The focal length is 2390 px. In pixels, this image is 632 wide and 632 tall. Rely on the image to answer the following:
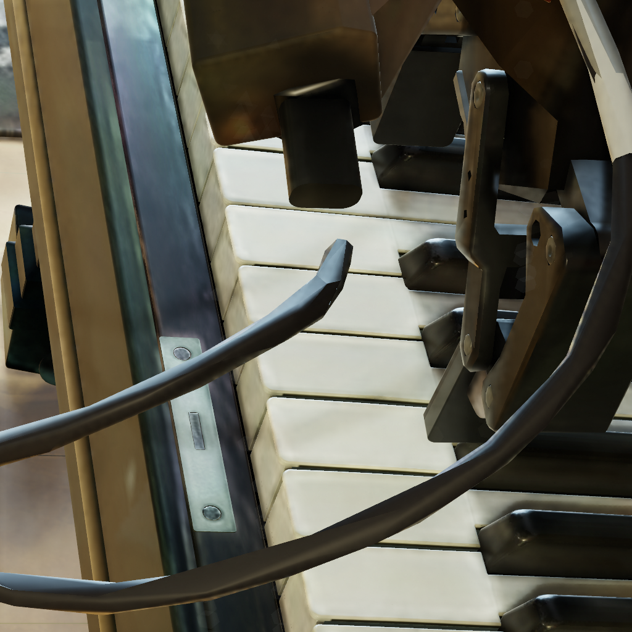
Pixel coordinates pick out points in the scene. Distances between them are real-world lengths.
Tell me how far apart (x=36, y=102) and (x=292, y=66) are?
38.0 centimetres

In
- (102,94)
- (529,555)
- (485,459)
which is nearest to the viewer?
(485,459)

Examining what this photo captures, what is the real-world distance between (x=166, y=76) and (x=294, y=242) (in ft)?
0.315

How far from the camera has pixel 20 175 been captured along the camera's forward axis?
5.820 feet

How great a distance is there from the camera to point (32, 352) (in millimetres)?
1608

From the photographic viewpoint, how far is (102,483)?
66.0 centimetres

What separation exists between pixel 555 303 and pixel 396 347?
0.465 ft

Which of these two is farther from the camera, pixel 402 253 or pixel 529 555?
pixel 402 253

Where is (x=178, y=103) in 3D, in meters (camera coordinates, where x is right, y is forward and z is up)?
(-0.043, 0.739, 0.066)

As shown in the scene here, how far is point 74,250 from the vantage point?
0.713 m

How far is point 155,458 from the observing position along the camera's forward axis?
0.611 meters

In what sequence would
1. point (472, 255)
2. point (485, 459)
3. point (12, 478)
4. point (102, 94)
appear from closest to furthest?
point (485, 459)
point (472, 255)
point (102, 94)
point (12, 478)

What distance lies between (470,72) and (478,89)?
28mm

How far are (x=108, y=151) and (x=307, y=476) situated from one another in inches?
5.73

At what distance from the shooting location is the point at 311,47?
409 mm

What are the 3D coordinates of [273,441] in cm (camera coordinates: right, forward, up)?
(-1.1, 60.2, -3.2)

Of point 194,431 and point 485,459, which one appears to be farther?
point 194,431

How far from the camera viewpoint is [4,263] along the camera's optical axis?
5.184ft

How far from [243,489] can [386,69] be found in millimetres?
205

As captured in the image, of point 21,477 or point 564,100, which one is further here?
point 21,477

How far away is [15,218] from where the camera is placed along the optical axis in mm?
1620

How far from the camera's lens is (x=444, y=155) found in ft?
2.225

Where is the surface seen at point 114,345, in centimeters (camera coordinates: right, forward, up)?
(-5.5, 65.4, -0.8)
